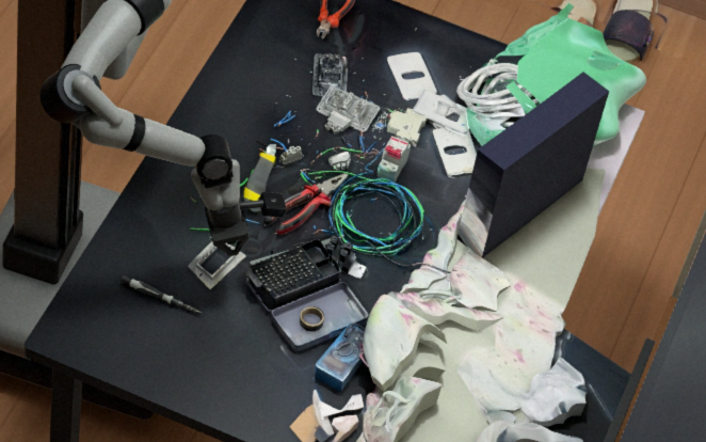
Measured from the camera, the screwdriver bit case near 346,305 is 4.22 m away.
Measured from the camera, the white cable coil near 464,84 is 4.55 m away.
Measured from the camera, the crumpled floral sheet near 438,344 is 4.17 m away.
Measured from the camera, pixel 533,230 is 4.38 m away.
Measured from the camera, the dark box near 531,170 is 4.22 m away.
